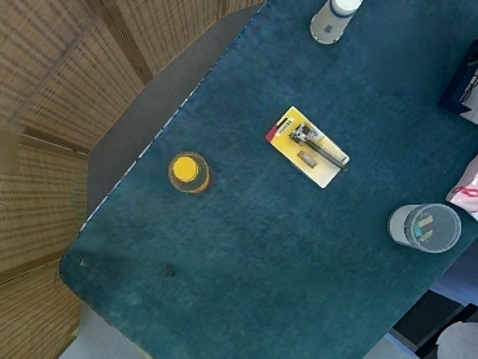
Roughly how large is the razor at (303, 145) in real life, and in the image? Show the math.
Physical span ≈ 19.4 cm
Edge pixels: (273, 118), (337, 176)
Span in the image = √((337 - 273)² + (176 - 118)²) = 86 px
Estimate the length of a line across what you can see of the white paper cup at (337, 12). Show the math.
Physical span ≈ 5.5 cm
Edge pixels: (326, 3), (348, 22)
Span in the image = √((348 - 326)² + (22 - 3)²) = 29 px
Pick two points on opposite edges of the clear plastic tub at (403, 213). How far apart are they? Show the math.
Physical span ≈ 8.6 cm
Edge pixels: (399, 243), (406, 204)
Span in the image = √((406 - 399)² + (243 - 204)²) = 40 px
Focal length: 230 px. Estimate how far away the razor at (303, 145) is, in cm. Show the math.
Depth = focal length · physical span / span in the image = 230 · 19.4 / 86 = 51.9 cm
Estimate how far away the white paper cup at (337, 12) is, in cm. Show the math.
Depth = focal length · physical span / span in the image = 230 · 5.5 / 29 = 43.6 cm
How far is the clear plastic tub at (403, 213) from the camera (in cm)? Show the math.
Depth = focal length · physical span / span in the image = 230 · 8.6 / 40 = 49.5 cm
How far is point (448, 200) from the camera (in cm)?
50.7
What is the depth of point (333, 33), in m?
0.485
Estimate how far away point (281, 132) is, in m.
0.515
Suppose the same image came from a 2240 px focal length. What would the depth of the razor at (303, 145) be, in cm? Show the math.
Depth = focal length · physical span / span in the image = 2240 · 19.4 / 86 = 505.3 cm
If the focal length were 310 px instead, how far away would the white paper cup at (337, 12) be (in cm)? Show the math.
Depth = focal length · physical span / span in the image = 310 · 5.5 / 29 = 58.8 cm
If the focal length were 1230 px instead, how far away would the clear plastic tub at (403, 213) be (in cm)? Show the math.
Depth = focal length · physical span / span in the image = 1230 · 8.6 / 40 = 264.4 cm
